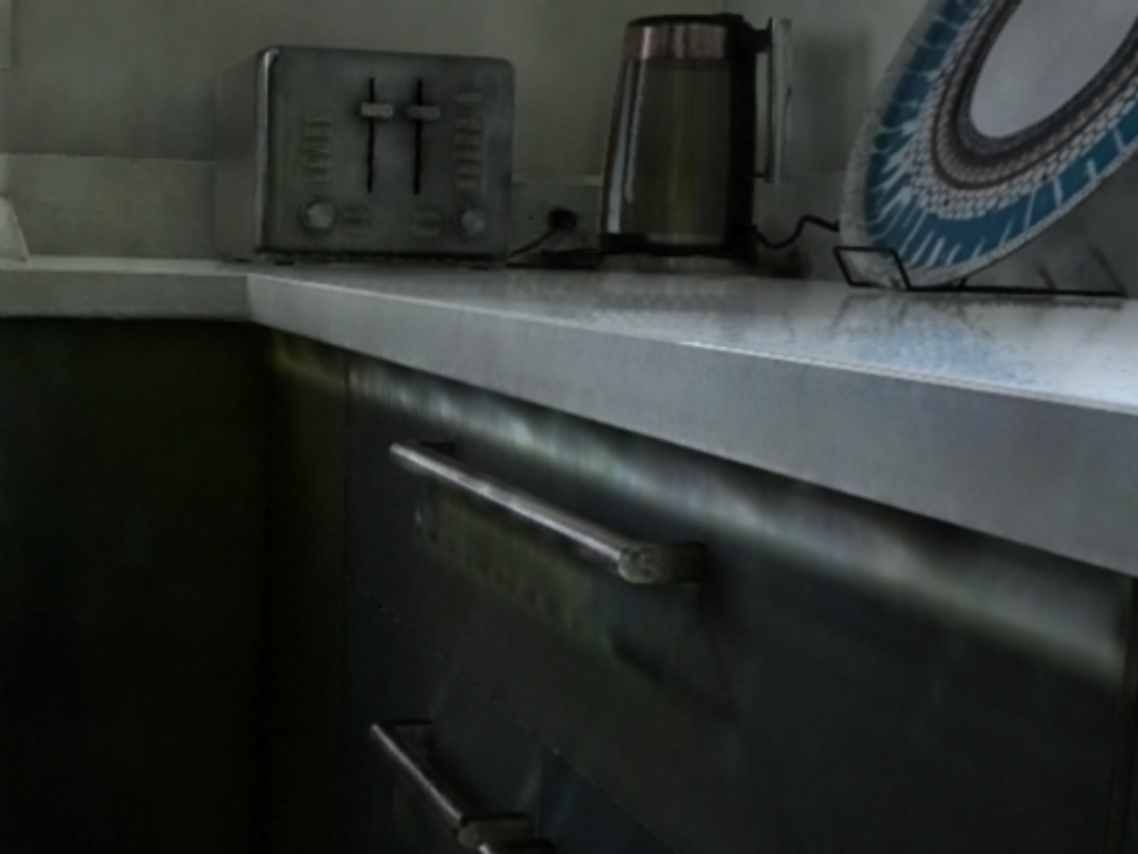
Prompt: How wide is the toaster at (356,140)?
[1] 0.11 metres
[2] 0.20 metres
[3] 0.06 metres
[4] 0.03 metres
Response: [2] 0.20 metres

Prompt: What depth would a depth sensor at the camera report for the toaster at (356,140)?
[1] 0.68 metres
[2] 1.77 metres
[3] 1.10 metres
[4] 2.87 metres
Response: [2] 1.77 metres

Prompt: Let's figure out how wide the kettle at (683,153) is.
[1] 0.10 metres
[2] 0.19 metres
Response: [2] 0.19 metres

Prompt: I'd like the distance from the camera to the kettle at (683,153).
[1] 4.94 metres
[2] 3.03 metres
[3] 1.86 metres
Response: [3] 1.86 metres

